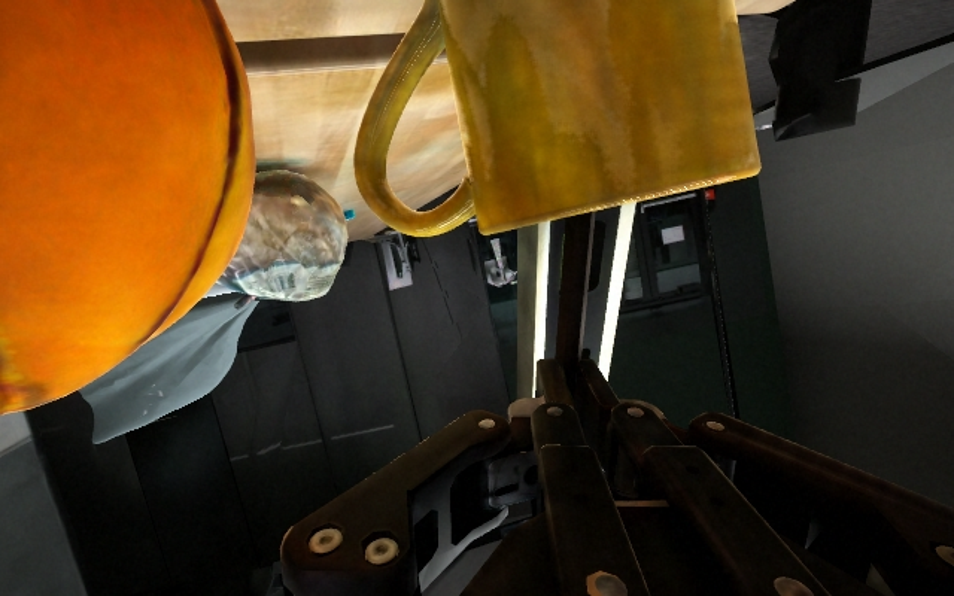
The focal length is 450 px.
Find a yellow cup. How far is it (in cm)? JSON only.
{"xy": [659, 64], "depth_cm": 10.6}
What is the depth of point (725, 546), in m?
0.070
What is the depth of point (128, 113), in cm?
6.8
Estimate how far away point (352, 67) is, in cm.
23.9
